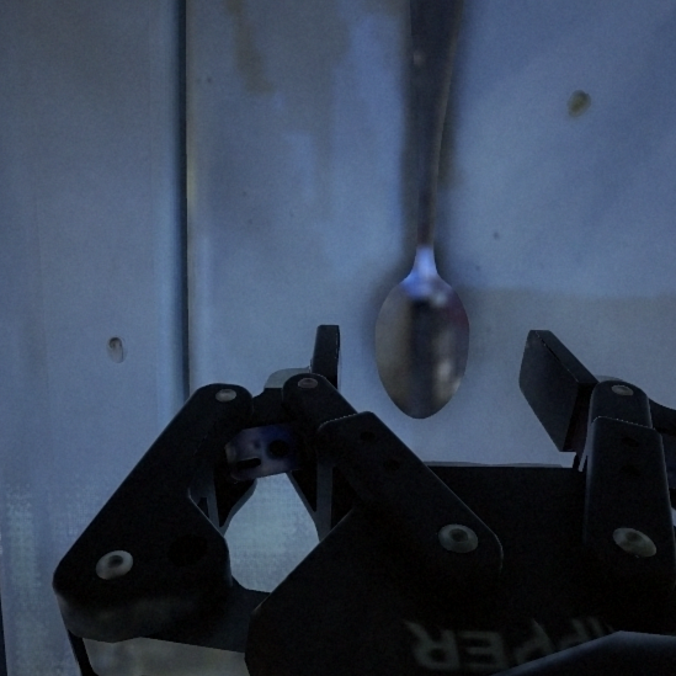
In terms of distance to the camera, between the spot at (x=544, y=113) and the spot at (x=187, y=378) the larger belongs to the spot at (x=187, y=378).
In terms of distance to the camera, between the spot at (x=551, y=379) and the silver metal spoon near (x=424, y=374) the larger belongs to the silver metal spoon near (x=424, y=374).
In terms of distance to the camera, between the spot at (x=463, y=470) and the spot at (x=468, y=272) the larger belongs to the spot at (x=468, y=272).
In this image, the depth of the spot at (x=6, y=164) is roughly 19.8 centimetres.
